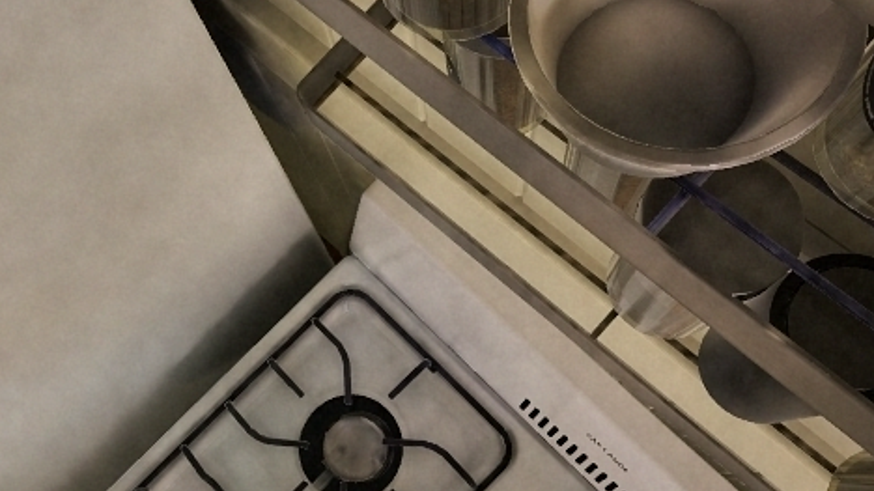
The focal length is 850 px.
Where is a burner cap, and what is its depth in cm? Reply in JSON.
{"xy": [366, 454], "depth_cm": 81.0}
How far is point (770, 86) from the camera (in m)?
0.203
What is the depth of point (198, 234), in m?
0.702
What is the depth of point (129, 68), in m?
0.490
